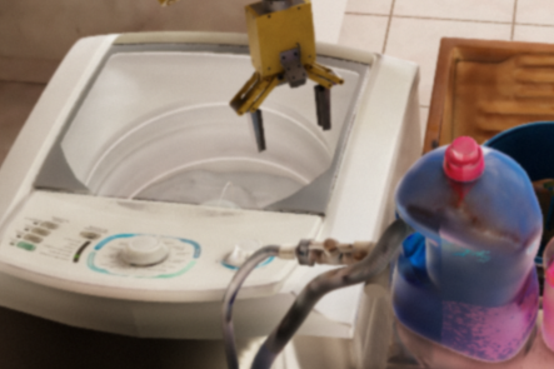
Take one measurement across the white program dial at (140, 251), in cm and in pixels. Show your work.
Physical size ≈ 6.3 cm
Edge pixels: (121, 251), (168, 251)
Size in the image = 168 − 121 = 47 px
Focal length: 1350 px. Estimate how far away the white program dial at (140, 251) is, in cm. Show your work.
Distance = focal length × physical size / size in the image = 1350 × 6.3 / 47 = 181.0 cm
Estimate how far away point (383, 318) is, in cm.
214.0
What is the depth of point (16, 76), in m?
3.518
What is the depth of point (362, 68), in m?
2.225
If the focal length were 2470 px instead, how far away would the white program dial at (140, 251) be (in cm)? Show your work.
Distance = focal length × physical size / size in the image = 2470 × 6.3 / 47 = 331.1 cm
